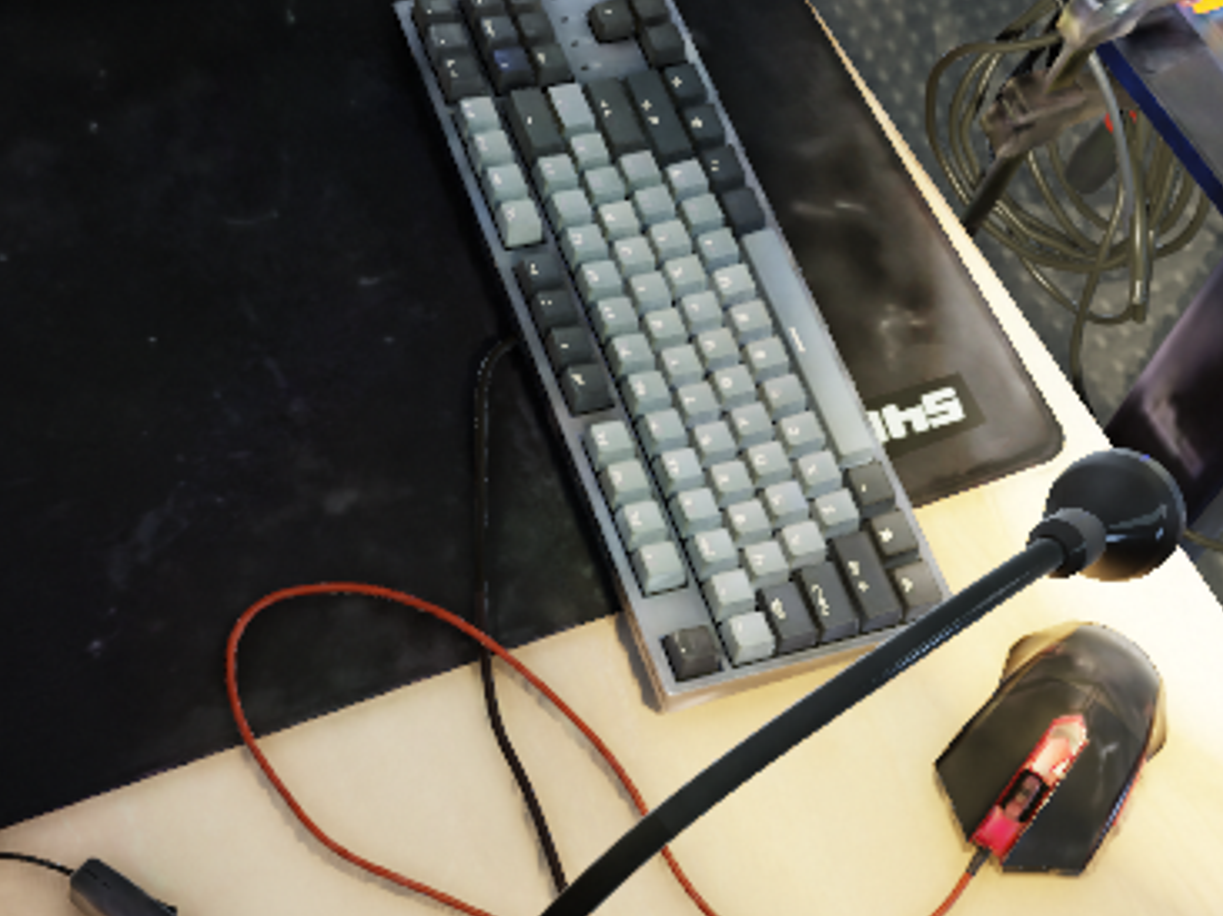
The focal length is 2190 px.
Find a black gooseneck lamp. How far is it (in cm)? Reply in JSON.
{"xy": [1117, 493], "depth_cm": 50.5}
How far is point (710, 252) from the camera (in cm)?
95.4
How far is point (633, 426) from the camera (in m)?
0.924
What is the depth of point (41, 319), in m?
0.954
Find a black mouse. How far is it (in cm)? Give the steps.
Pixel: (1010, 773)
Opposite edges: (971, 875), (1126, 638)
Span in the image = sqrt((1126 - 971)^2 + (875 - 638)^2) = 283 px
True span: about 11.6 cm
Depth = focal length * true span / span in the image = 2190 * 11.6 / 283 = 89.8 cm
